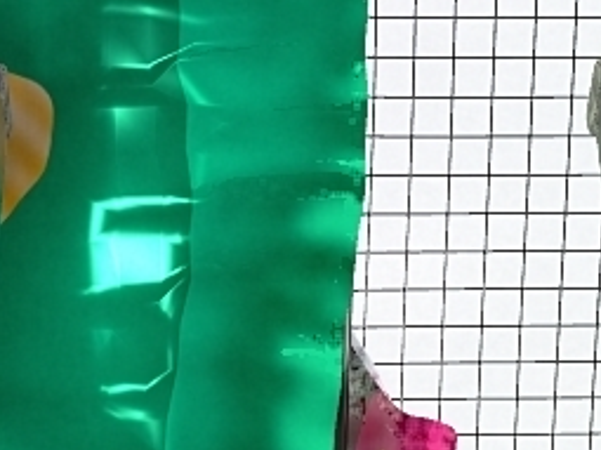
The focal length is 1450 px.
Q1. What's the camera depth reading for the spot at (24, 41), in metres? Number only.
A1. 0.103

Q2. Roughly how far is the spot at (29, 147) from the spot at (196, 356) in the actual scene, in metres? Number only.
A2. 0.021

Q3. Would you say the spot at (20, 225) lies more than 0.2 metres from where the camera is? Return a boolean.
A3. false

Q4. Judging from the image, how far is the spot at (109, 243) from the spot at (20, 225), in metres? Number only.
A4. 0.007

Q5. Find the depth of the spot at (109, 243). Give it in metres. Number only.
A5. 0.109

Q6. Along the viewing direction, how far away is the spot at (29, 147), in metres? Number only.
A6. 0.106

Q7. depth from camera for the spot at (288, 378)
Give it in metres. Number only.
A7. 0.111

